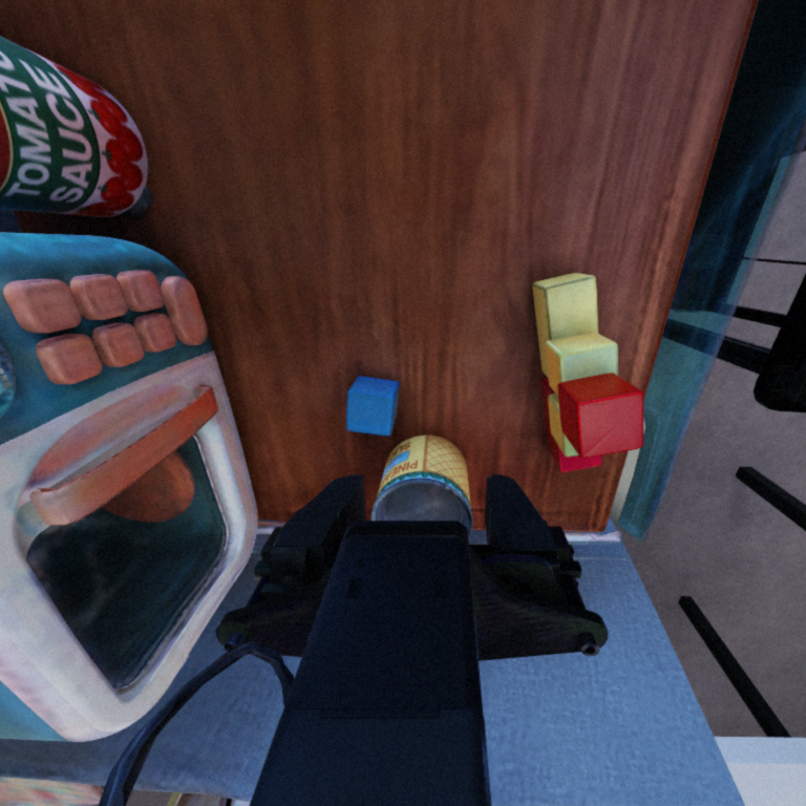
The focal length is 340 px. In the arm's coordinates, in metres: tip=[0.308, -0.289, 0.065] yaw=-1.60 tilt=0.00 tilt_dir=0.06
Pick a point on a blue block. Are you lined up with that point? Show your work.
Blue block: pixel (368, 391)
Where the gripper would land: (432, 393)
Offset right in the picture ≈ -0.039 m
Offset up in the picture ≈ 0.013 m
Picture right, in the arm's axes = (cos(yaw), sin(yaw)) = (cos(-1.60), sin(-1.60)) = (-0.029, -1.000)
Picture up, in the arm's axes = (-sin(yaw), cos(yaw)) = (1.000, -0.029)
Move = offset right × picture right + offset up × picture up = -0.039 × (-0.029, -1.000) + 0.013 × (1.000, -0.029) = (0.014, 0.039) m
Goal = tip + move = (0.308, -0.289) + (0.014, 0.039) = (0.322, -0.250) m
Length of the move = √(0.014² + 0.039²) = 0.041 m
Lined up (within 0.02 m)? 0.041 ≥ 0.02, so no
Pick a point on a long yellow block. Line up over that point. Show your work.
Long yellow block: pixel (577, 293)
Where the gripper would land: (432, 393)
Offset right in the picture ≈ 0.082 m
Offset up in the picture ≈ 0.072 m
Picture right, in the arm's axes = (cos(yaw), sin(yaw)) = (cos(-1.60), sin(-1.60)) = (-0.029, -1.000)
Picture up, in the arm's axes = (-sin(yaw), cos(yaw)) = (1.000, -0.029)
Move = offset right × picture right + offset up × picture up = 0.082 × (-0.029, -1.000) + 0.072 × (1.000, -0.029) = (0.070, -0.084) m
Goal = tip + move = (0.308, -0.289) + (0.070, -0.084) = (0.378, -0.373) m
Length of the move = √(0.070² + (-0.084)²) = 0.109 m
Already lined up (within 0.02 m)? 0.109 ≥ 0.02, so no
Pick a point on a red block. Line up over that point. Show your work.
Red block: pixel (605, 428)
Where the gripper would land: (432, 393)
Offset right in the picture ≈ 0.081 m
Offset up in the picture ≈ 0.019 m, ignoring height (the point only appears below the landing spot because of the viewpoint)
Picture right, in the arm's axes = (cos(yaw), sin(yaw)) = (cos(-1.60), sin(-1.60)) = (-0.029, -1.000)
Picture up, in the arm's axes = (-sin(yaw), cos(yaw)) = (1.000, -0.029)
Move = offset right × picture right + offset up × picture up = 0.081 × (-0.029, -1.000) + 0.019 × (1.000, -0.029) = (0.017, -0.082) m
Goal = tip + move = (0.308, -0.289) + (0.017, -0.082) = (0.325, -0.371) m
Length of the move = √(0.017² + (-0.082)²) = 0.084 m
Already lined up (within 0.02 m)? 0.084 ≥ 0.02, so no
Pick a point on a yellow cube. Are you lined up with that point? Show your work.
Yellow cube: pixel (569, 361)
Where the gripper would land: (432, 393)
Offset right in the picture ≈ 0.072 m
Offset up in the picture ≈ 0.042 m
Picture right, in the arm's axes = (cos(yaw), sin(yaw)) = (cos(-1.60), sin(-1.60)) = (-0.029, -1.000)
Picture up, in the arm's axes = (-sin(yaw), cos(yaw)) = (1.000, -0.029)
Move = offset right × picture right + offset up × picture up = 0.072 × (-0.029, -1.000) + 0.042 × (1.000, -0.029) = (0.040, -0.073) m
Goal = tip + move = (0.308, -0.289) + (0.040, -0.073) = (0.348, -0.362) m
Length of the move = √(0.040² + (-0.073)²) = 0.083 m
Lined up (within 0.02 m)? 0.083 ≥ 0.02, so no
